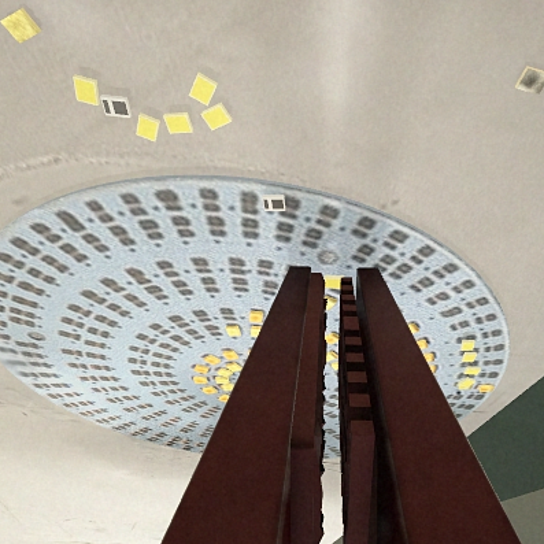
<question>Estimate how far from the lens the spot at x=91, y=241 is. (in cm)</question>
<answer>8.7</answer>
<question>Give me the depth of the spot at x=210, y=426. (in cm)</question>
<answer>15.3</answer>
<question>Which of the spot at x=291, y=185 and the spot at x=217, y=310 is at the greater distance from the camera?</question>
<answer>spot at x=217, y=310</answer>
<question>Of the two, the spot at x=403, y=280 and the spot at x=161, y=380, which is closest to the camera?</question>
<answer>spot at x=403, y=280</answer>
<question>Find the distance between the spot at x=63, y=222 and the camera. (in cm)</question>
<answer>8.4</answer>
